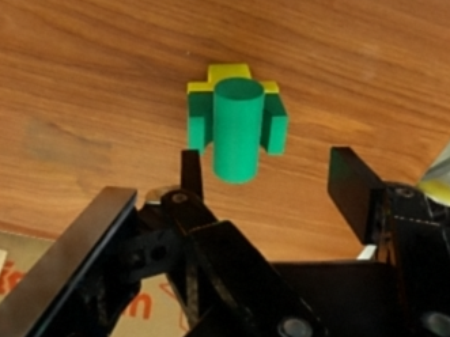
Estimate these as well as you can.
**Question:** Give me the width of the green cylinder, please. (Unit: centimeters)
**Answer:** About 2.8 cm.

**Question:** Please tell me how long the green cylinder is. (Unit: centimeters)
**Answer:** About 6.6 cm.

